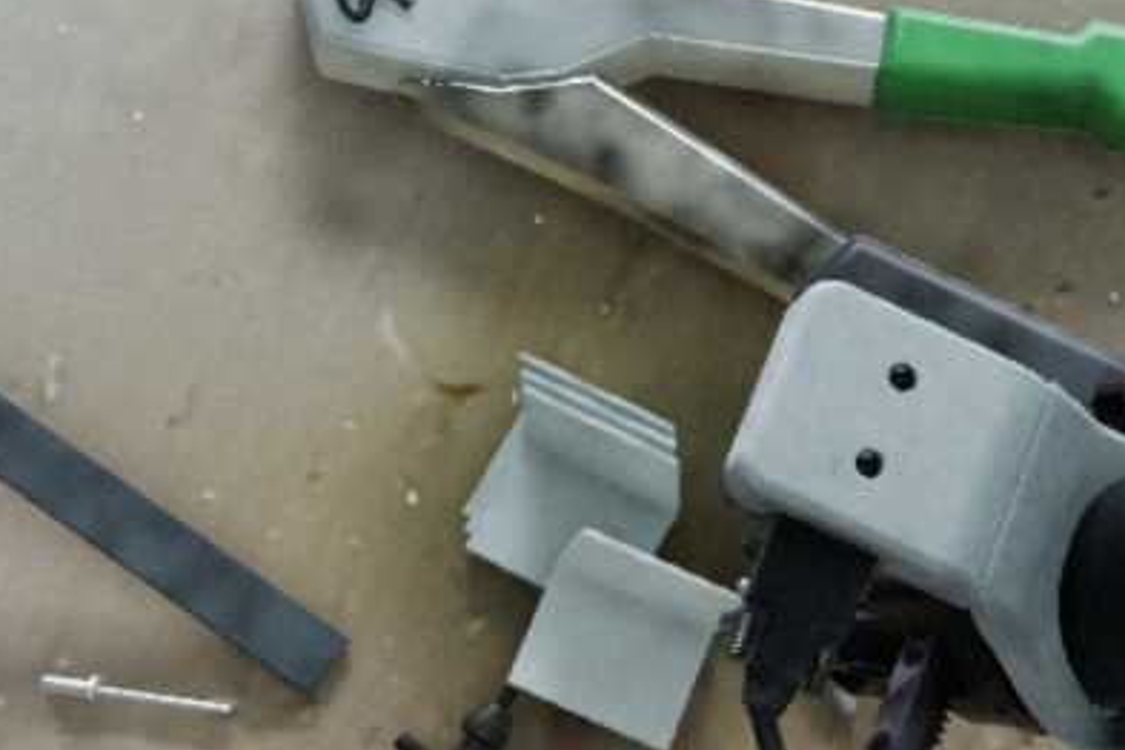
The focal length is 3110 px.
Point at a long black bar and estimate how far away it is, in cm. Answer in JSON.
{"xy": [70, 493], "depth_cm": 77.6}
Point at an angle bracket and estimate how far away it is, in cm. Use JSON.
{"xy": [576, 651], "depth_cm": 75.4}
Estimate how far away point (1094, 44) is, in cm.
78.4
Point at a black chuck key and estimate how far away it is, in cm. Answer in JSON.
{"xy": [496, 725], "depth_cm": 74.8}
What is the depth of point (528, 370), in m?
0.763
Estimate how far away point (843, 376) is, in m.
0.602
